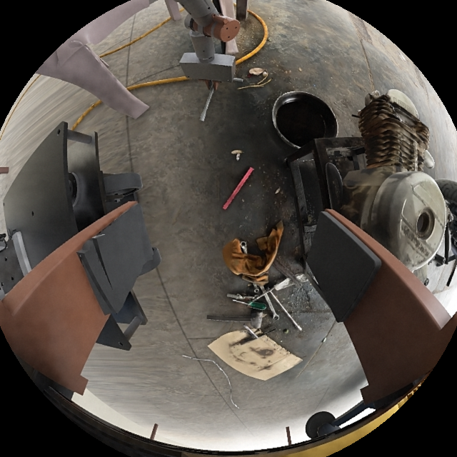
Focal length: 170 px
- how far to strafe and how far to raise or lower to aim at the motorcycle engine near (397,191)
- Aiming the tool tip at the motorcycle engine near (397,191) without moving forward requires 7.5 inches to the right and 0.6 inches up.
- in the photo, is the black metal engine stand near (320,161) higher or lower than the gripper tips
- In the photo, the black metal engine stand near (320,161) appears higher than the gripper tips.
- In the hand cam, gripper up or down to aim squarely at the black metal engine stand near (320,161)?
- In image space, the end effector points at the black metal engine stand near (320,161) after moving up.
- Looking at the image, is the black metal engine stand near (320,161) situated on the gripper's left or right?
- With respect to the fingers, the black metal engine stand near (320,161) is located on the right.
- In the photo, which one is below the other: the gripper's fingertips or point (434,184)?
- The gripper's fingertips appear below point (434,184) in the photo.
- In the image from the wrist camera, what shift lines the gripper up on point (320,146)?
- You point straight at point (320,146) after moving 7.0 inches to the right and 2.1 inches up.
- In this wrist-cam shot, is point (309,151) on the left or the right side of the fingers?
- With the gripper as reference, point (309,151) sits to the right.
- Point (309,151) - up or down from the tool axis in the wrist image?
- Judging by the wrist camera, the tool tip reaches alignment with point (309,151) by moving up.
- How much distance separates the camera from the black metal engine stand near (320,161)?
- The black metal engine stand near (320,161) has a depth from the camera of 11.4 inches.
